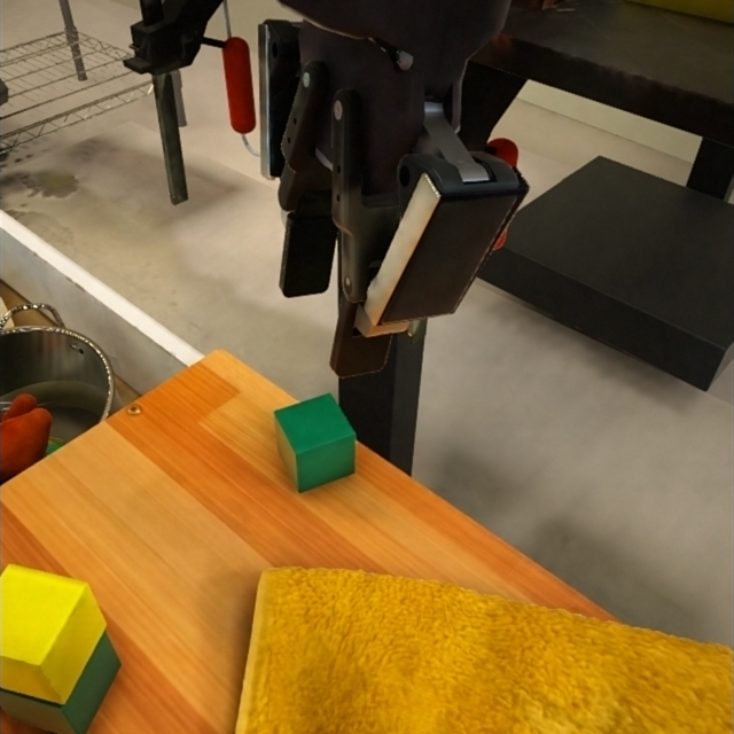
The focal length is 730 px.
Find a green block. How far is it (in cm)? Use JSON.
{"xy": [320, 459], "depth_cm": 33.1}
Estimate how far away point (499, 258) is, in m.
1.27
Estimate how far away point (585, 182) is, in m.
1.42
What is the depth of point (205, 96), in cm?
202.8
